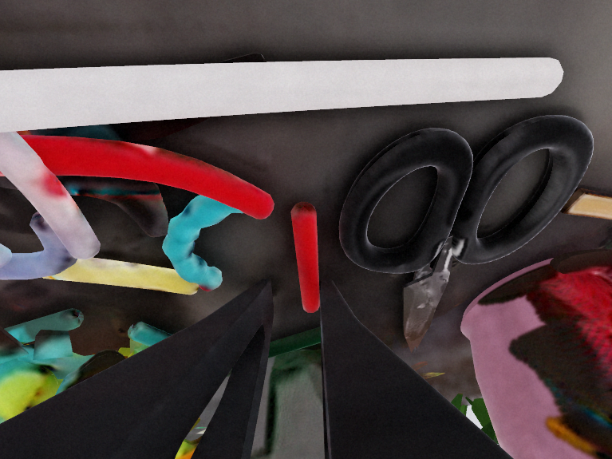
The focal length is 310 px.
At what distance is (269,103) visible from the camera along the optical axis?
0.05 m

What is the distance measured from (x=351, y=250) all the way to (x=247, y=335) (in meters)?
0.03

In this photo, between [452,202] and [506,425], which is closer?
[452,202]

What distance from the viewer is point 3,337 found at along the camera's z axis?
8.3cm

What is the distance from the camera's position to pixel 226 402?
0.264 feet

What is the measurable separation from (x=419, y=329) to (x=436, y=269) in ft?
0.16

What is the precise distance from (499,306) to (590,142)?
7.5 centimetres

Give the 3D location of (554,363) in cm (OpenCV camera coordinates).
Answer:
(8.1, 4.3, 9.5)

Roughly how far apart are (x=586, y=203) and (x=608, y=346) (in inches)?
1.74

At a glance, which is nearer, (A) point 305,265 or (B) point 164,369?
(B) point 164,369

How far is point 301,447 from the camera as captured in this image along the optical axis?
10.1cm

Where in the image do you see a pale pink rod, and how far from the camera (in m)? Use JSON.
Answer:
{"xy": [45, 202], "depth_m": 0.055}

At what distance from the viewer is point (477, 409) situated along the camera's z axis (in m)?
0.22

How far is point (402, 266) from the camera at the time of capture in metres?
0.09

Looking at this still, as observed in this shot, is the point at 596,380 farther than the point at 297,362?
No

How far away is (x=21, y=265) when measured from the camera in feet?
0.22

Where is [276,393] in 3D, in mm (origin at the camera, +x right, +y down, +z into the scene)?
(-10, 61, 117)

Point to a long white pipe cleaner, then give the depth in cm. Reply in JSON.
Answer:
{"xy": [141, 96], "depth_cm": 4.3}

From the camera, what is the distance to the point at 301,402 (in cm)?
11.3

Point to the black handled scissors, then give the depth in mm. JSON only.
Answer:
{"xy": [428, 147], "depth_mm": 63}
